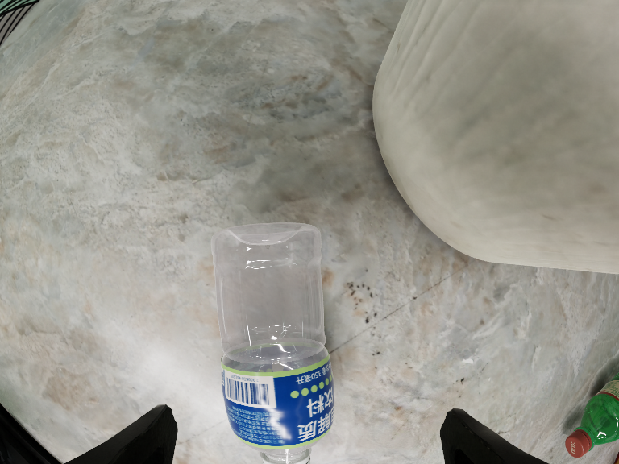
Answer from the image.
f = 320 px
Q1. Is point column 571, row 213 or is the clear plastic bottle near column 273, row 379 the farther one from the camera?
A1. The clear plastic bottle near column 273, row 379

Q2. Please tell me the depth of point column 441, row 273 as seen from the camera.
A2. 22.1 cm

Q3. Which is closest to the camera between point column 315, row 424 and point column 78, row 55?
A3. Point column 315, row 424

